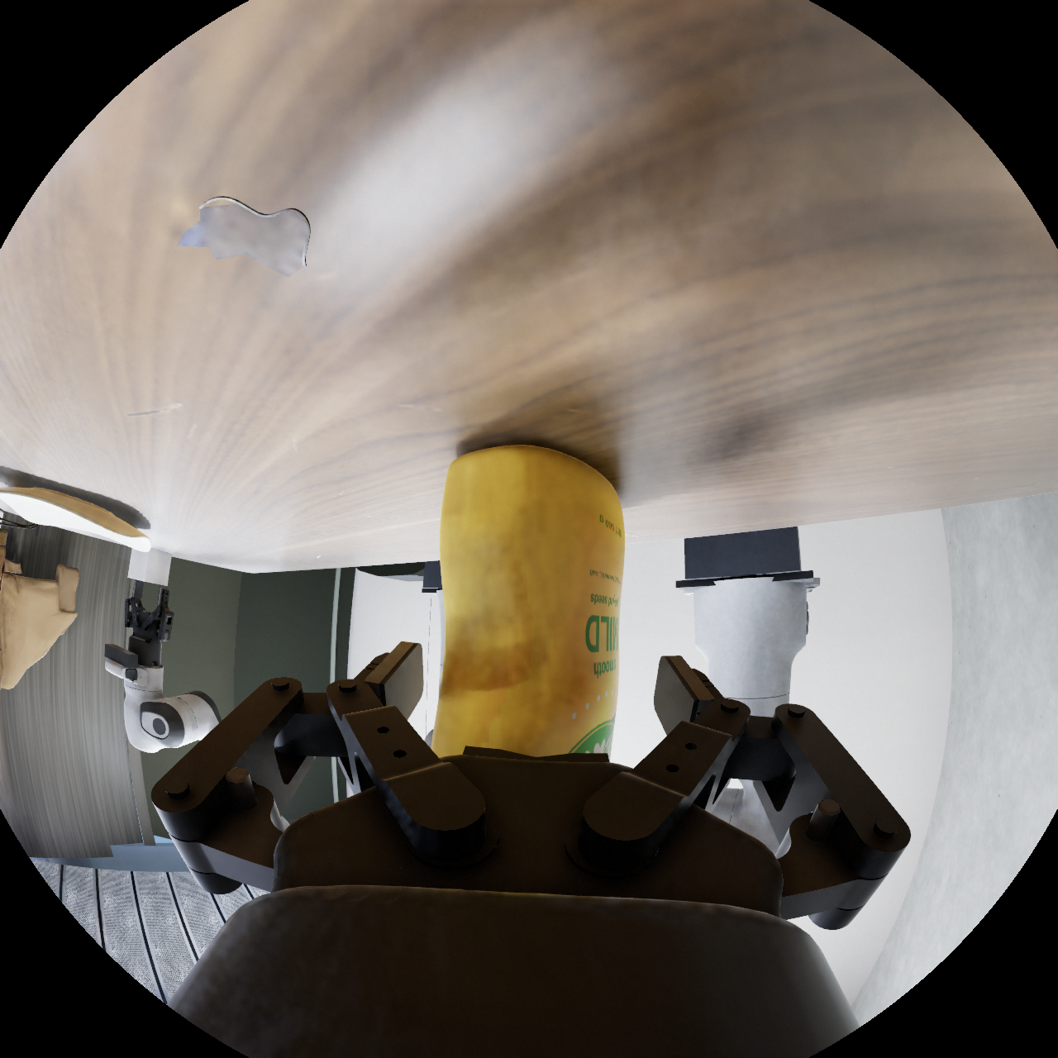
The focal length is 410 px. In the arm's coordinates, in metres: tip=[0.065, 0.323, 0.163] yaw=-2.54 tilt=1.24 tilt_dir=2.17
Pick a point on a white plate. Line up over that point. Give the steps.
White plate: at (88, 517)
Where the gripper would land: (548, 477)
Gap right in the image: about -0.377 m
Gap up in the image: about -0.030 m
Image right, in the arm's axes = (cos(yaw), sin(yaw)) = (cos(-2.54), sin(-2.54)) = (-0.824, -0.566)
Image up, in the arm's axes = (-sin(yaw), cos(yaw)) = (0.566, -0.824)
Move = gap right * image right + gap up * image up = -0.377 * (-0.824, -0.566) + (-0.030) * (0.566, -0.824) = (0.294, 0.238) m
Target = tip + move = (0.065, 0.323) + (0.294, 0.238) = (0.359, 0.561) m
Distance to move = sqrt(0.294^2 + 0.238^2) = 0.378 m
Lined up already (within 0.02 m)? 0.378 >= 0.02, so no
